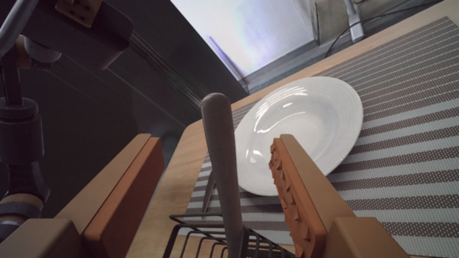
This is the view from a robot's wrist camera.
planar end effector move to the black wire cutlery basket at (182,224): left 3.5 cm, down 11.4 cm
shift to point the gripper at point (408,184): right 17.8 cm, down 9.7 cm
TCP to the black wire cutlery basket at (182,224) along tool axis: 6.1 cm
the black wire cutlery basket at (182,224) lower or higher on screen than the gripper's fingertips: lower
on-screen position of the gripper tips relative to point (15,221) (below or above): above
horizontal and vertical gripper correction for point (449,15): right 31.3 cm, up 5.4 cm
